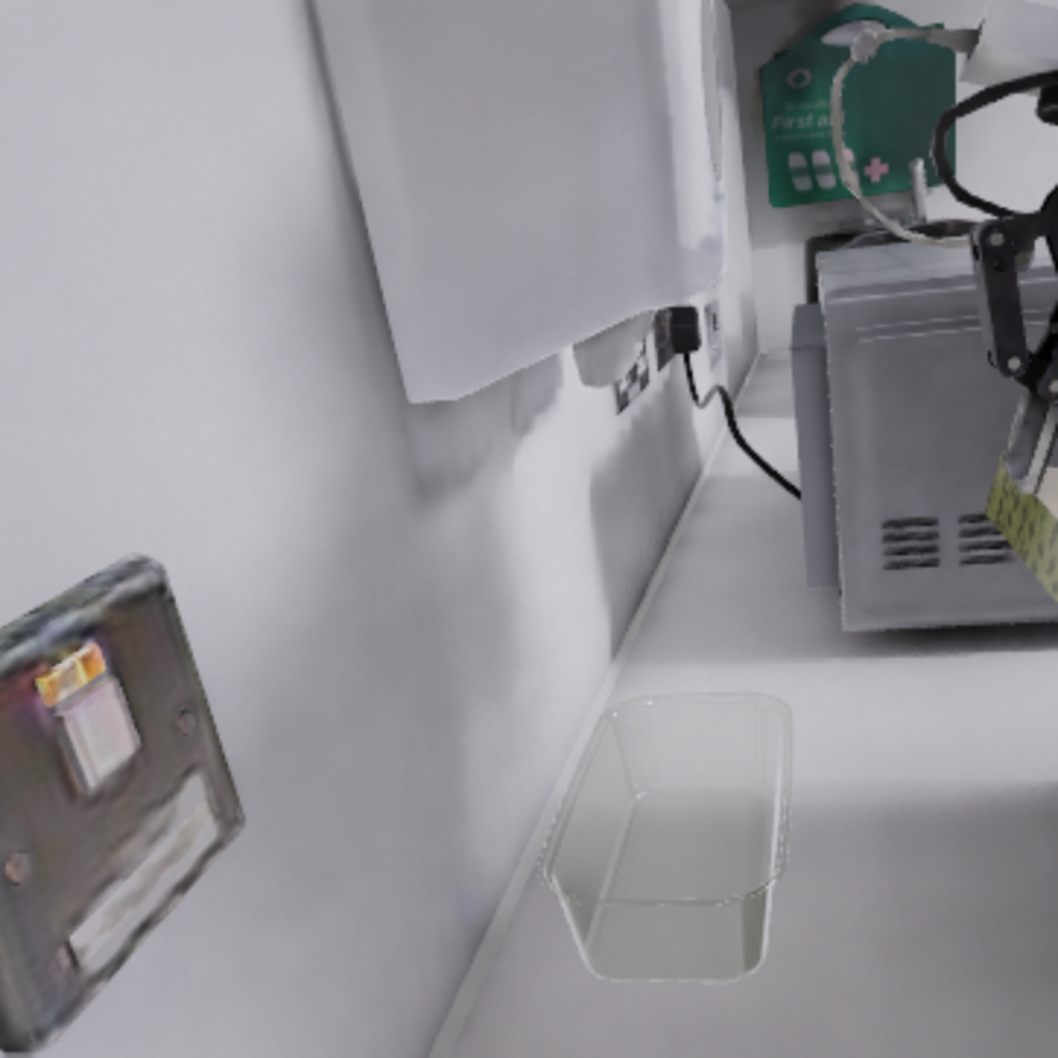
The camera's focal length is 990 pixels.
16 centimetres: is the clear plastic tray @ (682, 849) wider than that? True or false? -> False.
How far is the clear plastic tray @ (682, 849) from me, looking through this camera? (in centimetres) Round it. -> 52
